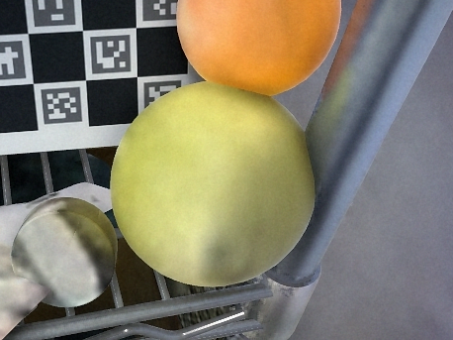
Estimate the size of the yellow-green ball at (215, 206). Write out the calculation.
Actual size ≈ 7.2 cm
Opposite edges: (190, 84), (231, 284)
Apparent size = sqrt((231 - 190)^2 + (284 - 84)^2) = 204 px
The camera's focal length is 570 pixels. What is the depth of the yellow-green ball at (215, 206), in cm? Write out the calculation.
Distance from the camera = focal length * actual size / apparent size = 570 * 7.2 / 204 = 20.1 cm
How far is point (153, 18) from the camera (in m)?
0.218
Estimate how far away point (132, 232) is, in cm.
20.4
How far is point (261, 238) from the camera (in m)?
0.191
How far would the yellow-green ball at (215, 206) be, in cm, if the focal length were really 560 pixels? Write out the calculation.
Distance from the camera = focal length * actual size / apparent size = 560 * 7.2 / 204 = 19.8 cm
